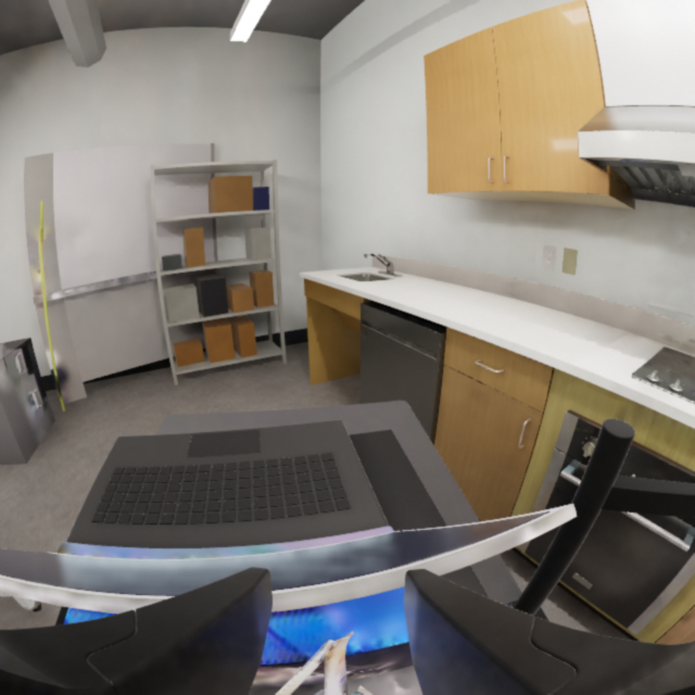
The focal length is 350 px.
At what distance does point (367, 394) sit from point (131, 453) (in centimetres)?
149.0

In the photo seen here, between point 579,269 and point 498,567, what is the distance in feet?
4.50

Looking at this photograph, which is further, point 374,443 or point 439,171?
point 439,171

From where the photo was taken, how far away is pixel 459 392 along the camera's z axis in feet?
4.18

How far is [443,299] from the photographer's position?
5.162ft

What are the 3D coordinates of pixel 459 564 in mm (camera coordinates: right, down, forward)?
(34, 66, 90)

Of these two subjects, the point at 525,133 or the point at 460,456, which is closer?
the point at 525,133

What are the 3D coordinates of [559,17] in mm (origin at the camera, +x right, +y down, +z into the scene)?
(759, -1178, 686)

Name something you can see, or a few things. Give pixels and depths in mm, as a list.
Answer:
- door [530, 91]: 933 mm
- drawer [475, 361]: 1178 mm
- laptop [159, 529]: 319 mm

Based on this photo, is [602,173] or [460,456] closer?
[602,173]

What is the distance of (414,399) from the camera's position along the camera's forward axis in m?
1.50

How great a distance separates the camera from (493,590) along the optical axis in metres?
0.35

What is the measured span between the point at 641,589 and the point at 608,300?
110.8cm

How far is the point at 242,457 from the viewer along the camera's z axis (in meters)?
0.46

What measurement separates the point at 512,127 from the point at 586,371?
950 millimetres

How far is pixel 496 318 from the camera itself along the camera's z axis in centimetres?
125.4

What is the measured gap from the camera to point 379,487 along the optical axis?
1.453ft

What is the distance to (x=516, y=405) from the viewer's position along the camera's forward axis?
3.411ft
